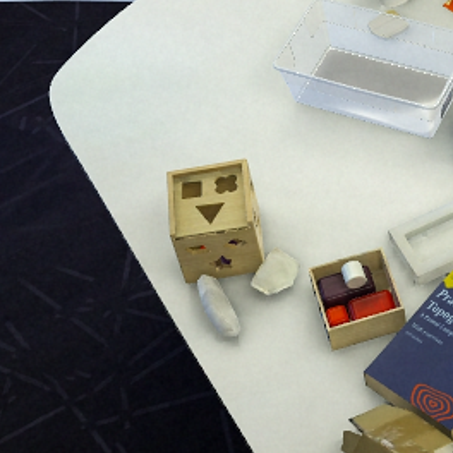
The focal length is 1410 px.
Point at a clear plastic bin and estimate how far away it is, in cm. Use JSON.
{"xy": [381, 71], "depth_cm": 273.8}
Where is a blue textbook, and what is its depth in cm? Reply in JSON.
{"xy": [450, 381], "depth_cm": 221.4}
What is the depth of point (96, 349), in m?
3.248
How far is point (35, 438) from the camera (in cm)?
310.2
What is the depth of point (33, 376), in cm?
321.1
